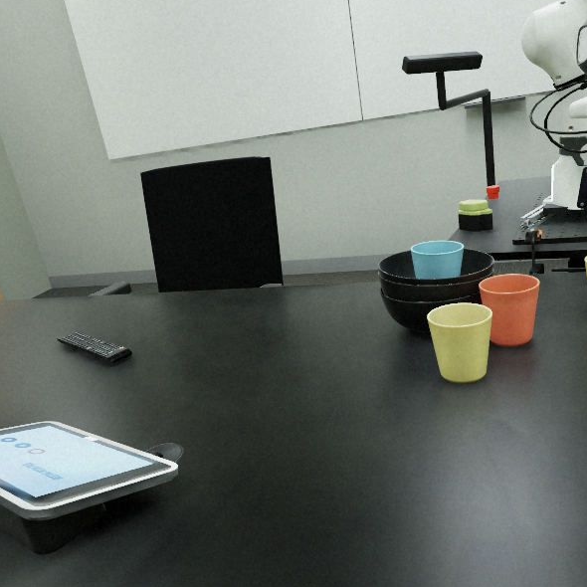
[request] From where this photo was taken, how far away is the orange cup at pixel 519,295? Use inches. Format: JSON
[reply] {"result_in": 29.2}
[request] From where this photo was taken, how far away is the black bowl at pixel 403,268? Use inches. Format: JSON
[reply] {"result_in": 37.2}
[request] From where this photo was taken, how far away is the spot at pixel 446,518? Use inches. Format: JSON
[reply] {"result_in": 19.4}
[request] From where this photo was taken, how far away is the white tablet at pixel 40,464? Use inches. Format: JSON
[reply] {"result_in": 22.7}
[request] From where this photo was taken, how far away is the spot at pixel 416,473? Use inches. Format: JSON
[reply] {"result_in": 22.1}
[request] From where this photo was taken, how far away is the spot at pixel 245,177? Use inches. Format: JSON
[reply] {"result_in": 61.0}
[request] the spot at pixel 152,504 or the spot at pixel 581,53 nearer to camera
Format: JSON
[reply] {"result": "spot at pixel 152,504"}
[request] Is the spot at pixel 150,548 nearer than 40 inches to the camera or not? Format: JSON
[reply] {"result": true}
